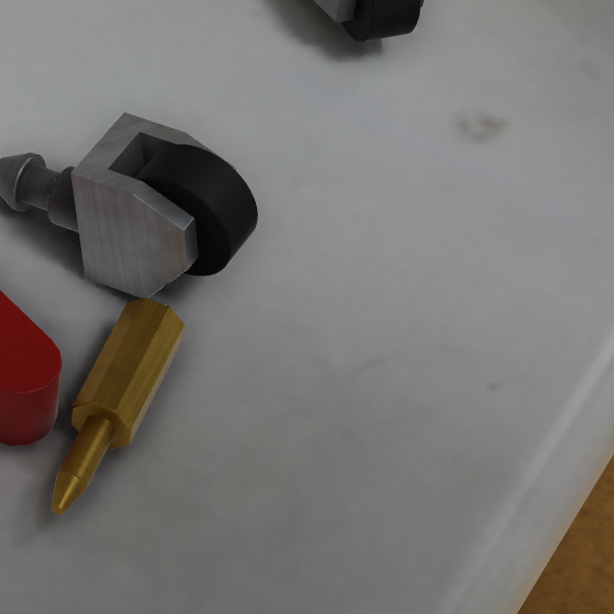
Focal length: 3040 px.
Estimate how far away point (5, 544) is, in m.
0.552
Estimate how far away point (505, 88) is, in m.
0.644
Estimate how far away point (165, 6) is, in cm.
65.6
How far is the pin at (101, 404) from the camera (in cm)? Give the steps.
Real size ≈ 1.3 cm
Edges: (79, 393), (140, 424)
Size in pixels = √((140 − 79)² + (424 − 393)²) = 68 px
Distance = focal length × real size / size in pixels = 3040 × 1.3 / 68 = 58.1 cm
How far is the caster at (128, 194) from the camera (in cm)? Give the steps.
Real size ≈ 3.1 cm
Edges: (81, 246), (186, 133)
Size in pixels = √((186 − 81)² + (246 − 133)²) = 154 px
Distance = focal length × real size / size in pixels = 3040 × 3.1 / 154 = 61.2 cm
